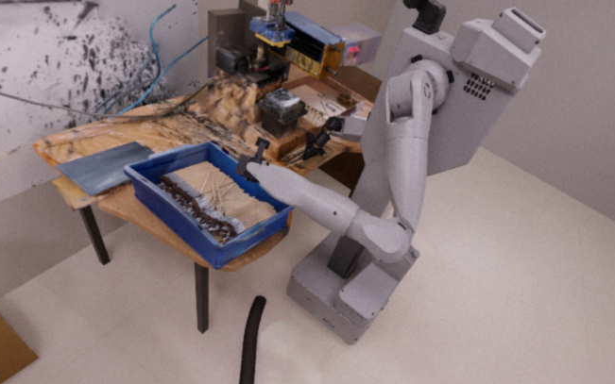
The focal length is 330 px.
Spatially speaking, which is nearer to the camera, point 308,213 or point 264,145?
point 308,213

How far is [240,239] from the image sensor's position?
0.97 m

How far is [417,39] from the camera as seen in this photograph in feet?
3.20

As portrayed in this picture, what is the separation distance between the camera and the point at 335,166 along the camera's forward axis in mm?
2701

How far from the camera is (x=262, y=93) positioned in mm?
1483

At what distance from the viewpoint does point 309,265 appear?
69.88 inches

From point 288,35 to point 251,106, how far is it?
0.33m

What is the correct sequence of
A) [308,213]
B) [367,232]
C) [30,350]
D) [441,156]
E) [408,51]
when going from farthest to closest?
[30,350]
[441,156]
[408,51]
[308,213]
[367,232]

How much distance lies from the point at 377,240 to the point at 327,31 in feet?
3.32

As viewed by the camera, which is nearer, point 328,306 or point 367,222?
point 367,222

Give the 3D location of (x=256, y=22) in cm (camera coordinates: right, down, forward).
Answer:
(-18.9, -64.8, 131.7)

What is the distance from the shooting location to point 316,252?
1.85 metres

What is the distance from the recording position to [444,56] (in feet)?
3.11

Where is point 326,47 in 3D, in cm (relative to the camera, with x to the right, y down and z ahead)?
(8.2, -56.9, 133.0)

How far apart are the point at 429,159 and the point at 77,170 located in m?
1.21

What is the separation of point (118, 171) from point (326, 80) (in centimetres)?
144.9

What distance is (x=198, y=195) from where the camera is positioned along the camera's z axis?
1.19m

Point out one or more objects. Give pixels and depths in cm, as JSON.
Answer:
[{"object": "dark grey block", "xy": [284, 106], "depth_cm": 141.6}, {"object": "wooden tray", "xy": [334, 87], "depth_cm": 221.3}]
